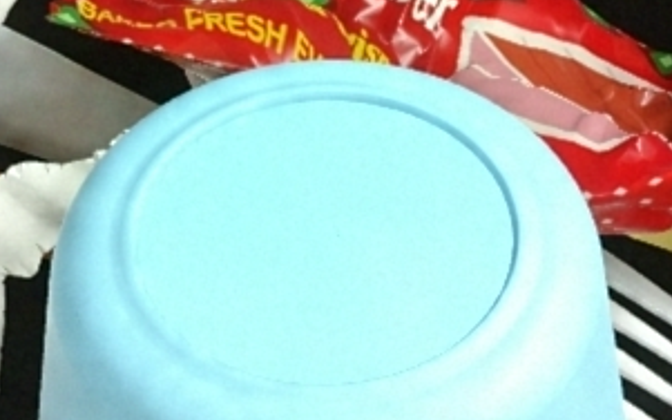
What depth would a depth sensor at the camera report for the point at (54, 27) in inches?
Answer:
25.4
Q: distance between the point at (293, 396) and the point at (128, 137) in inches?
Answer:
1.6
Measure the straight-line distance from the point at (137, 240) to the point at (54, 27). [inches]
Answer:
5.5
